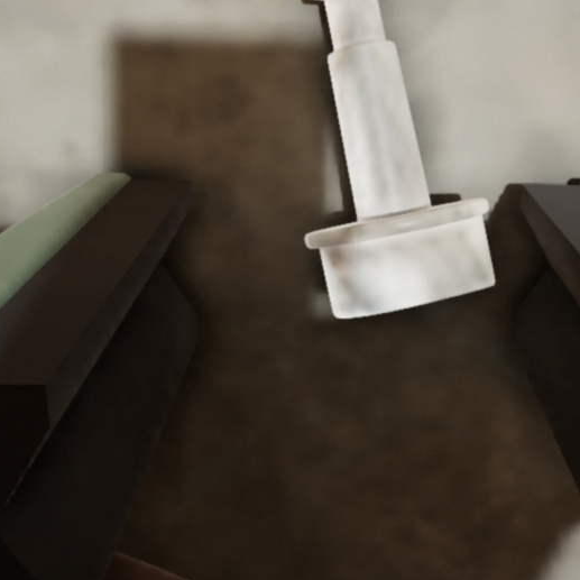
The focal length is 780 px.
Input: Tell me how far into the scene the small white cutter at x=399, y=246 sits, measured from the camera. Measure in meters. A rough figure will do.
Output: I'd say 0.08 m.
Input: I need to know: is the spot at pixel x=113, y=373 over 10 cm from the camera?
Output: Nope
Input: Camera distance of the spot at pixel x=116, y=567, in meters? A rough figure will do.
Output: Somewhere near 0.08 m.
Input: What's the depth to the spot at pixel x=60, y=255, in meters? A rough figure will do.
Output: About 0.07 m from the camera.
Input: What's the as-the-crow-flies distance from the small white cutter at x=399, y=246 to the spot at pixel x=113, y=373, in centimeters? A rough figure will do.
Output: Roughly 3 cm.
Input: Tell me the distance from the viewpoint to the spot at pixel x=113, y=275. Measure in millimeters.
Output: Close to 68 mm.
